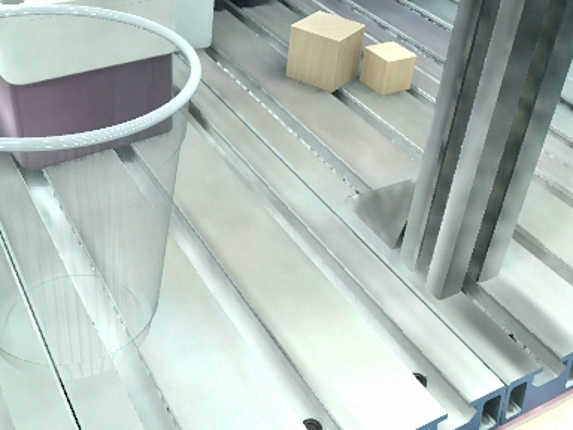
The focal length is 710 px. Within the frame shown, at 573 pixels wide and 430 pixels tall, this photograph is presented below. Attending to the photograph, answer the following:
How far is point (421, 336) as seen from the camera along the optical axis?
9.08 inches

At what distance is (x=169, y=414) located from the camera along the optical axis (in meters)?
0.21

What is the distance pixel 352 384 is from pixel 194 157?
13.4 cm

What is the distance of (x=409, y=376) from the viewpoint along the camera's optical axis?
216mm

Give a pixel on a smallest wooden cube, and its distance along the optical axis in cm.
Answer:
(390, 57), 36.0 cm

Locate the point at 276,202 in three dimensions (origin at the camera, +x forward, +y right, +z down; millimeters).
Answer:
(297, -4, -5)

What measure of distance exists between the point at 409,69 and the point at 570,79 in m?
0.09

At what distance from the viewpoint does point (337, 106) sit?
355mm

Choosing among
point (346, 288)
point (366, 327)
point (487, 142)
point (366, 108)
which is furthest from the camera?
point (366, 108)

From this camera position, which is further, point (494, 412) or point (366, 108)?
point (366, 108)

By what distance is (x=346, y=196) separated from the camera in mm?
292

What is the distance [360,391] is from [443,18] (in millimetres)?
327

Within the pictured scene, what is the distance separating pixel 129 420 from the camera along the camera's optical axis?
195 mm

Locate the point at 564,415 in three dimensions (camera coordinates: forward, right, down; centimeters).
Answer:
(20.7, 8.1, 5.9)

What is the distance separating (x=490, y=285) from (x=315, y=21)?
17.8cm

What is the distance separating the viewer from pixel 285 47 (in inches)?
16.26

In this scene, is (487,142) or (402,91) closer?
(487,142)

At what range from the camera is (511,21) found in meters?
0.19
